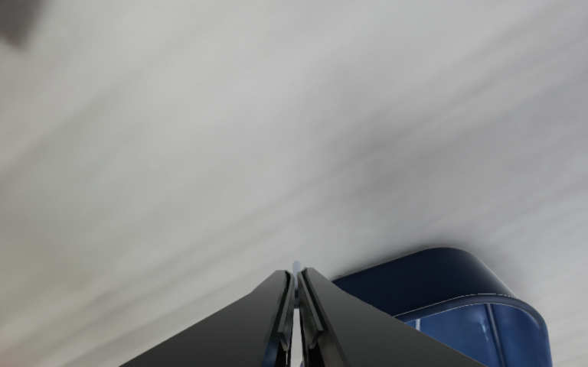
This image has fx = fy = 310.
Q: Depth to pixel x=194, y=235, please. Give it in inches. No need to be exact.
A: 9 in
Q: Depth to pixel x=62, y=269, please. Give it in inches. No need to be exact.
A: 10 in
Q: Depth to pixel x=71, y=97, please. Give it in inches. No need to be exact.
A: 7 in
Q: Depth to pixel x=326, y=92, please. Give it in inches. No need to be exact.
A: 7 in
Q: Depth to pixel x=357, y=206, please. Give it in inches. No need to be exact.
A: 9 in
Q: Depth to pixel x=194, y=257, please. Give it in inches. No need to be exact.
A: 10 in
